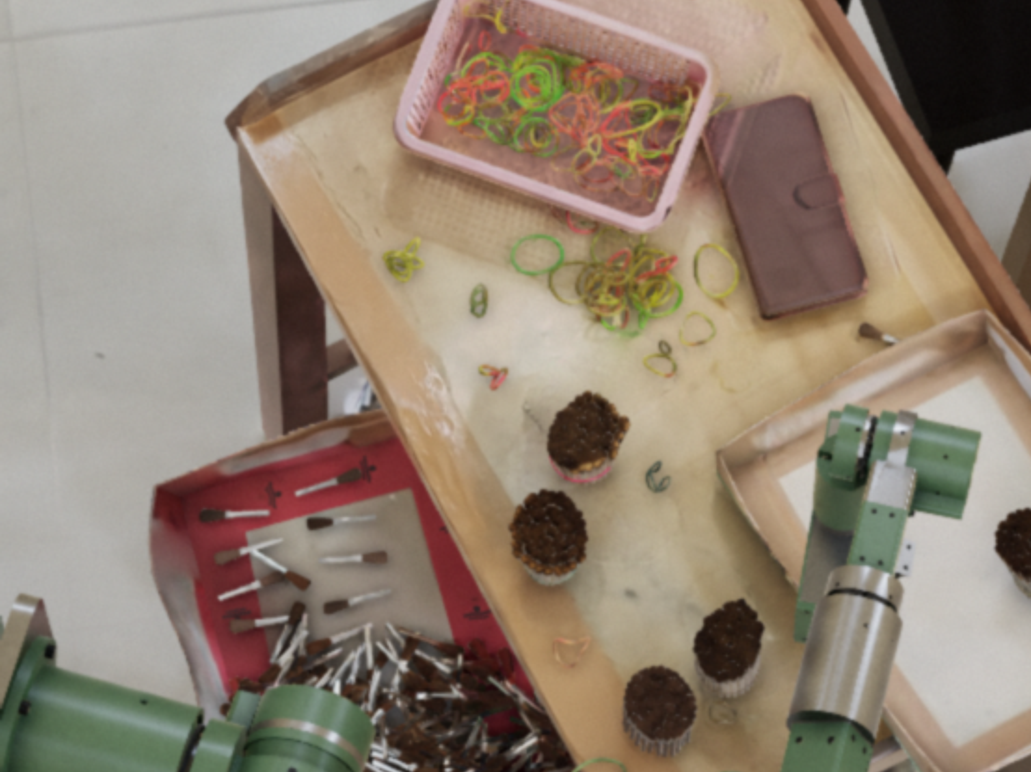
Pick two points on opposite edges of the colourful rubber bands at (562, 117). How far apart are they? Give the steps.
True span ≈ 9.2 cm
Edges: (550, 164), (580, 57)
Span in pixels = √((580 - 550)² + (164 - 57)²) = 111 px
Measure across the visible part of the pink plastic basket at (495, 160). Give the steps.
True span ≈ 23.2 cm
Edges: (419, 52), (693, 151)
Span in pixels = √((693 - 419)² + (151 - 52)²) = 291 px
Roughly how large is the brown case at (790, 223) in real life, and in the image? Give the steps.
True span ≈ 17.8 cm
Edges: (753, 104), (817, 308)
Span in pixels = √((817 - 753)² + (308 - 104)²) = 214 px
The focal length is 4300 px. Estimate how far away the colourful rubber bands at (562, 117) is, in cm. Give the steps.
Distance from the camera = focal length · true span / span in pixels = 4300 · 9.2 / 111 = 356.4 cm
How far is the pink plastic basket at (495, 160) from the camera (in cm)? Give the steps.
Distance from the camera = focal length · true span / span in pixels = 4300 · 23.2 / 291 = 342.8 cm
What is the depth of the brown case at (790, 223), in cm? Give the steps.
Distance from the camera = focal length · true span / span in pixels = 4300 · 17.8 / 214 = 357.7 cm
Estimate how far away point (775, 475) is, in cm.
335.0
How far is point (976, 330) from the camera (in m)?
3.382
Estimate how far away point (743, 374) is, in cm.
338.6
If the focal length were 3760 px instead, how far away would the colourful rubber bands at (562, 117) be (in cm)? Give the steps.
Distance from the camera = focal length · true span / span in pixels = 3760 · 9.2 / 111 = 311.6 cm
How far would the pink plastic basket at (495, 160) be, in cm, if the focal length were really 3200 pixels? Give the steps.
Distance from the camera = focal length · true span / span in pixels = 3200 · 23.2 / 291 = 255.1 cm
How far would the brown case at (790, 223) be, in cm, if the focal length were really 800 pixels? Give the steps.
Distance from the camera = focal length · true span / span in pixels = 800 · 17.8 / 214 = 66.5 cm
